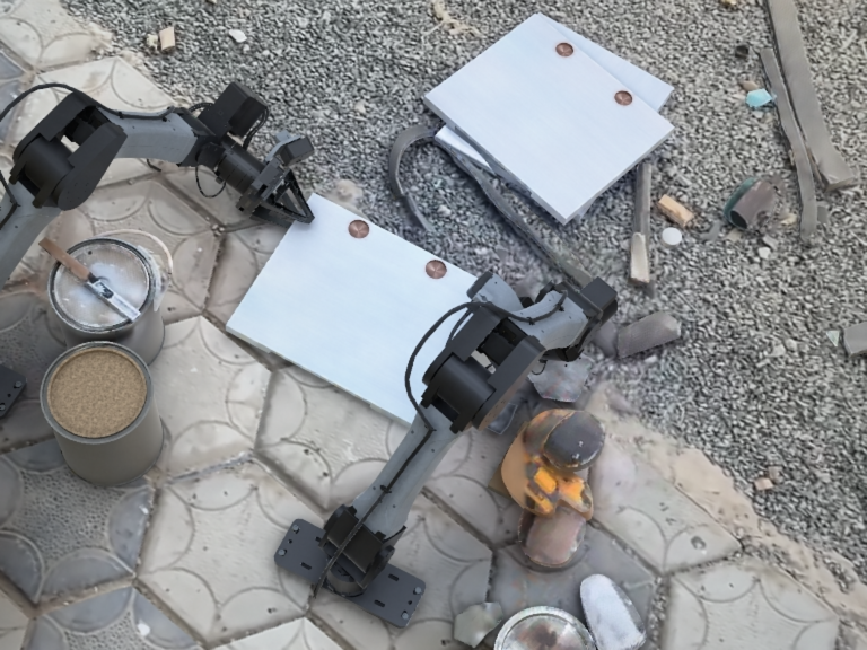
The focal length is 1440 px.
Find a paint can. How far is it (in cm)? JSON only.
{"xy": [142, 332], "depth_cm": 194.9}
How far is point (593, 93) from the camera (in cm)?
227.9
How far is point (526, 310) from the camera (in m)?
1.765
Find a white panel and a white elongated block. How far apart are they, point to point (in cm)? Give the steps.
White panel: pixel (553, 84), depth ~ 228.1 cm
White elongated block: pixel (612, 617), depth ~ 191.5 cm
Offset across the image ~ 77.1 cm
Depth offset = 228.1 - 191.5 = 36.6 cm
Total distance = sqrt(offset across the image**2 + depth offset**2) = sqrt(77.1**2 + 36.6**2) = 85.3 cm
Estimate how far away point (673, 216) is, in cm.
222.1
